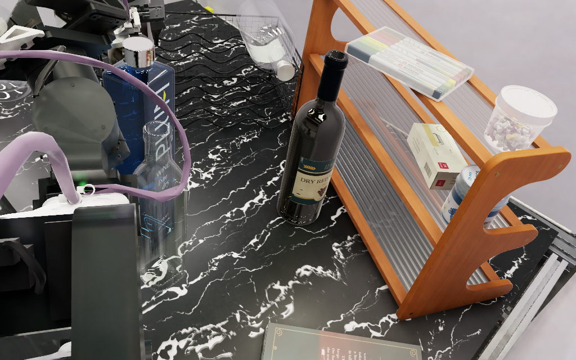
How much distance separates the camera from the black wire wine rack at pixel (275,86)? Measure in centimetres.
103.4
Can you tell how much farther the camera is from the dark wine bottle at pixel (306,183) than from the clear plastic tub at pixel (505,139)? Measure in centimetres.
20.5
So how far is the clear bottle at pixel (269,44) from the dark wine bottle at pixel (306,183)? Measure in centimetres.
29.3
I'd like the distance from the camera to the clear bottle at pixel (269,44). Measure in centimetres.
85.3
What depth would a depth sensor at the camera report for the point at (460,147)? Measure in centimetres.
98.1
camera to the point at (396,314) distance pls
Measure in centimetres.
67.7
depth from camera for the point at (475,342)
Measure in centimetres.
67.3
